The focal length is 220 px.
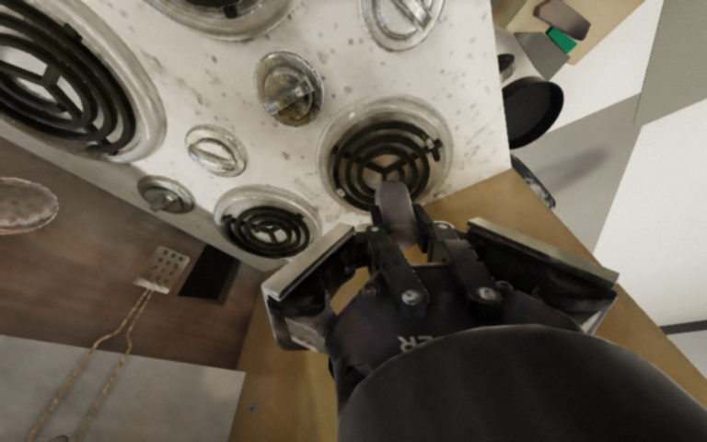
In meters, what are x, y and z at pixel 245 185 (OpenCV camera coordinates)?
(-0.118, -0.039, 0.238)

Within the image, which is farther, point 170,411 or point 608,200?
point 608,200

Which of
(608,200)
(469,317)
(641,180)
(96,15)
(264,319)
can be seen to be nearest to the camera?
(469,317)

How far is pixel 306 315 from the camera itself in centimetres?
7.8

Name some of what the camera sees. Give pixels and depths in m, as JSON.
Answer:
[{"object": "hob knob", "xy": [155, 194], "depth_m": 0.231}, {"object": "hanging spatula", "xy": [140, 281], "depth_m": 0.194}]

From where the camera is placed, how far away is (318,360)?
22.4 centimetres

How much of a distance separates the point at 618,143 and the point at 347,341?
4.242 ft

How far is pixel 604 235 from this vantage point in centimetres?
123.4

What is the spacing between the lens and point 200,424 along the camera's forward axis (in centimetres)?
21.5

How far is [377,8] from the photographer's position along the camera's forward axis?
13.0 cm

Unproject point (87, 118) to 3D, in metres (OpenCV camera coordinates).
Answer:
(-0.204, -0.079, 0.167)

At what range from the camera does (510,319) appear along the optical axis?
7.0 cm

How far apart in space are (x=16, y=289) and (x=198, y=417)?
0.610 feet

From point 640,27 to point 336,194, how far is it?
97.6 centimetres

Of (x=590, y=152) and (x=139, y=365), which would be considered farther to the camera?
(x=590, y=152)

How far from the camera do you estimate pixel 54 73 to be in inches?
5.87

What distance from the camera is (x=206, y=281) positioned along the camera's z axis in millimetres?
293

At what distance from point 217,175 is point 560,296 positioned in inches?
10.54
